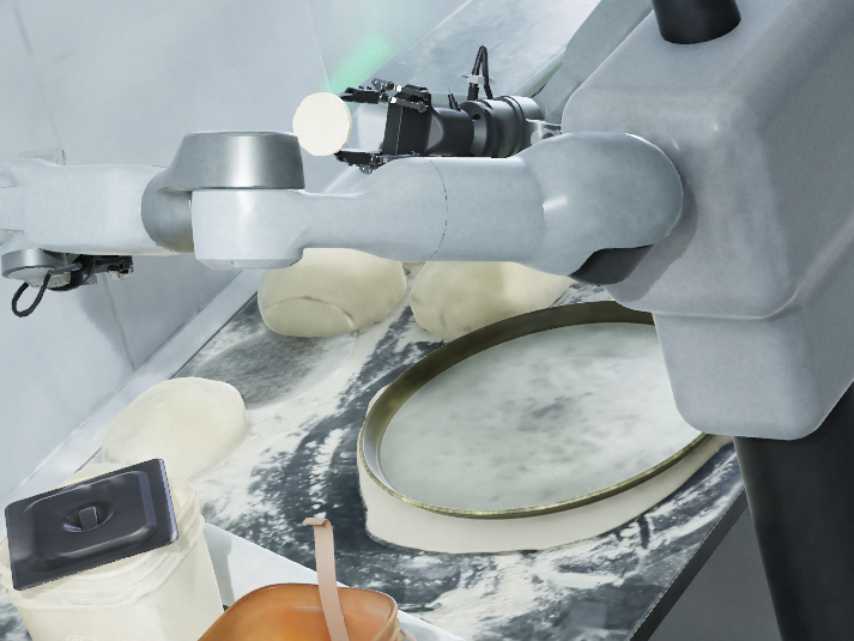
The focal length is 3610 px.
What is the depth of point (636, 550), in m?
3.573
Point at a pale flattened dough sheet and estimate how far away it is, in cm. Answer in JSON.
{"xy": [444, 532], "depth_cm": 367.1}
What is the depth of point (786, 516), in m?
3.416
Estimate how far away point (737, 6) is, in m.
3.238
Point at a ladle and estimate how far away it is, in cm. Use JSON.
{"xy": [329, 600], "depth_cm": 322.0}
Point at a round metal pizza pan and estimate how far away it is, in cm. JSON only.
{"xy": [473, 430], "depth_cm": 383.4}
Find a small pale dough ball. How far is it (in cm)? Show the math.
Pixel: (320, 112)
Edge pixels: (322, 92), (322, 155)
Span in pixels = 155 − 92 = 63 px
Physical span ≈ 6.4 cm
Depth = focal length × physical span / span in pixels = 3610 × 6.4 / 63 = 366.7 cm
